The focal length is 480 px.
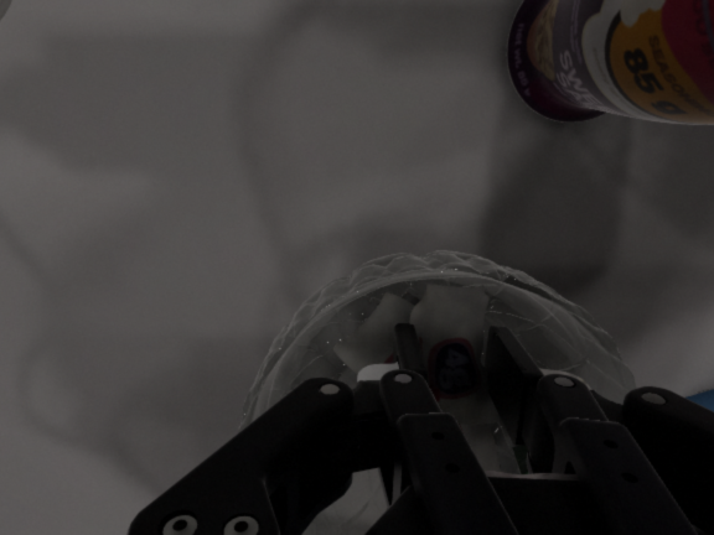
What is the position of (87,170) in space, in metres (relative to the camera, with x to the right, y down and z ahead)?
(-0.098, -0.035, 0.172)

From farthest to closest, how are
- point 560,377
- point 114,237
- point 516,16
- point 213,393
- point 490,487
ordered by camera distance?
point 213,393
point 114,237
point 516,16
point 560,377
point 490,487

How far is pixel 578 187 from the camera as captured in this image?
7.10 inches

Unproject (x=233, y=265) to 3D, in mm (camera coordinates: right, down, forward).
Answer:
(-48, -1, 184)

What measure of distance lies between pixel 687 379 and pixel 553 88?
141 mm

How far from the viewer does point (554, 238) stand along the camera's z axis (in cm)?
18.6

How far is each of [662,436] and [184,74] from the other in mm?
175

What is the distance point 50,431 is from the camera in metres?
0.202

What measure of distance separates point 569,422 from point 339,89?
4.97 inches

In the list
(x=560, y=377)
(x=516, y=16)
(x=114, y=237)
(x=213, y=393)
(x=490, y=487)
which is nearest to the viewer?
(x=490, y=487)

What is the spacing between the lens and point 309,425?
102 millimetres

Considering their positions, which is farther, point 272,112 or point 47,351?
point 47,351

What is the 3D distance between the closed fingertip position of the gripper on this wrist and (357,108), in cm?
9.1

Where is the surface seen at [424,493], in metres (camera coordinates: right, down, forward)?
(0.011, 0.037, 0.079)

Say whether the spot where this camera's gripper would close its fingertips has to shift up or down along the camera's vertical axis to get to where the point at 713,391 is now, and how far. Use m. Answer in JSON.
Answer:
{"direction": "down", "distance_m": 0.024}

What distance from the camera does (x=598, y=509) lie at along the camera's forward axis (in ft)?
0.261

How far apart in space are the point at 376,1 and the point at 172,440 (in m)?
0.190

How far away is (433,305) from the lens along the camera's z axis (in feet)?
0.506

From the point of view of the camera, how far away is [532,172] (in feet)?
0.585

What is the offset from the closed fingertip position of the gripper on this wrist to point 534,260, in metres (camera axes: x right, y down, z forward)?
(0.037, -0.031, 0.021)

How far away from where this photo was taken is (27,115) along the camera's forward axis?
0.165 meters

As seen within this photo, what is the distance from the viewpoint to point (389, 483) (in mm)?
117

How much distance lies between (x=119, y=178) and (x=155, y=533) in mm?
136

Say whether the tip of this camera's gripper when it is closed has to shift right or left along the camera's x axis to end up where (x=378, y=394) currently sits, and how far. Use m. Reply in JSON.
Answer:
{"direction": "left", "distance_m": 0.026}

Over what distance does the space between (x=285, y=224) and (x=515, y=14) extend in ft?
0.352

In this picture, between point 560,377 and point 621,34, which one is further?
point 560,377
